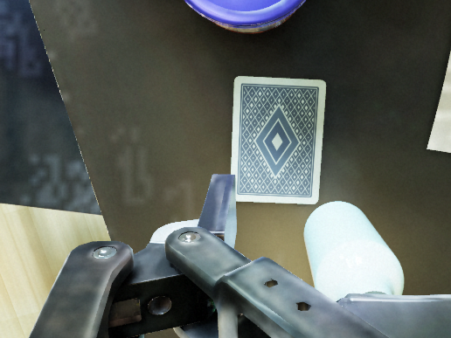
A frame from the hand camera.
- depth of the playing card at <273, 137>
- 33.9 centimeters from the camera.
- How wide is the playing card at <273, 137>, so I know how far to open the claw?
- Something like 6.3 centimeters.
